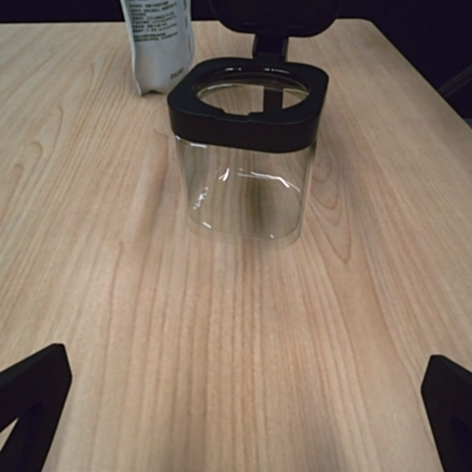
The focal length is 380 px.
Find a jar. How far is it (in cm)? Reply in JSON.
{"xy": [239, 138], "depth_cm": 17.0}
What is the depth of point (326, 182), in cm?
26.7
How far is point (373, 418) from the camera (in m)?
0.152
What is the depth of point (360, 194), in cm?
25.7
